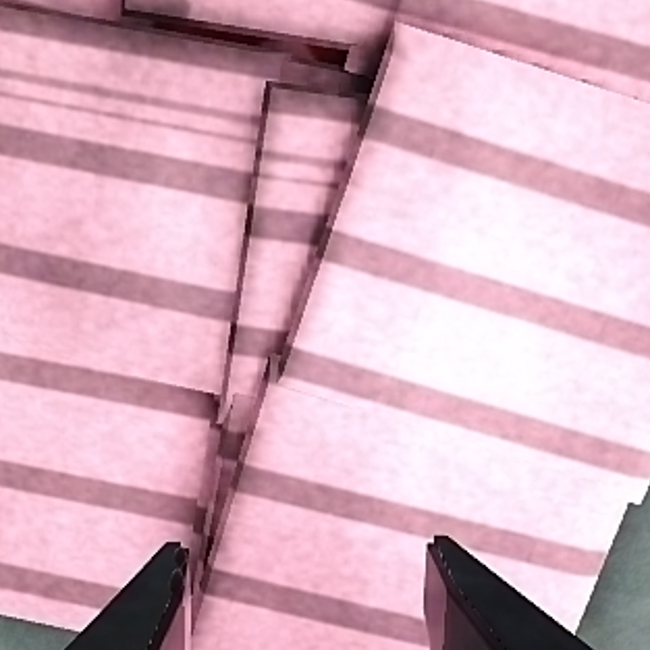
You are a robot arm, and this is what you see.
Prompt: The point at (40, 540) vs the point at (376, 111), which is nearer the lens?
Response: the point at (376, 111)

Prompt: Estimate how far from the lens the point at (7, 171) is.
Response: 0.206 metres

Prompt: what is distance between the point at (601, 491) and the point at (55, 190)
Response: 0.137 metres

